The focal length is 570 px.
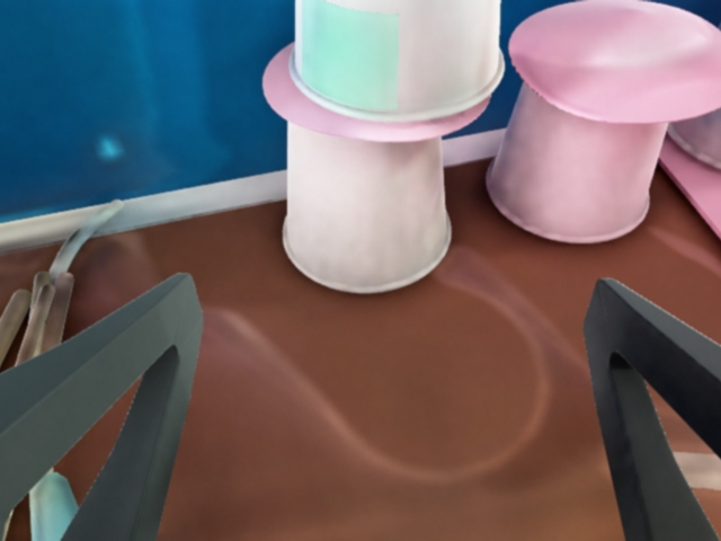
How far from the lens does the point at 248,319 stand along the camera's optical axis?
213 mm

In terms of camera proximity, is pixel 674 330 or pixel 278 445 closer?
pixel 674 330

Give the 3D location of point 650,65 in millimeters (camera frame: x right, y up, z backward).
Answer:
(92, 65, -178)

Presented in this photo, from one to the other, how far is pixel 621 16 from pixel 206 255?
0.176 metres

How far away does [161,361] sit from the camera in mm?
109

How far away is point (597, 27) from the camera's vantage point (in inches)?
7.39

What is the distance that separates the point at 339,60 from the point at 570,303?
12.4cm

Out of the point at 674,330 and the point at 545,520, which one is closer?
the point at 674,330

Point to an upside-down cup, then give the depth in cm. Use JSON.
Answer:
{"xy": [353, 223], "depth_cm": 19.9}

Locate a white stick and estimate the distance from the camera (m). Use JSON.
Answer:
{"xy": [71, 250], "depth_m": 0.232}

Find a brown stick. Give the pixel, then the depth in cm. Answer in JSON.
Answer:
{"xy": [39, 308], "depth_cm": 20.5}

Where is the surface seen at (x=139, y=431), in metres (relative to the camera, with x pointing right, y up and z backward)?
(-0.040, -0.029, -0.103)

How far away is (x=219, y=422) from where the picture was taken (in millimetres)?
186

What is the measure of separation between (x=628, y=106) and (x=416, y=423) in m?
0.119

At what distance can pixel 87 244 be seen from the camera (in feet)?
0.794

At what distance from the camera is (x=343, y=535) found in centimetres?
16.2

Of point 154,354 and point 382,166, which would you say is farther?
point 382,166

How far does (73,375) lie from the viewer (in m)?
0.076

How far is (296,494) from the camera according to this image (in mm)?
170

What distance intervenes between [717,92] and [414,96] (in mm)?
99
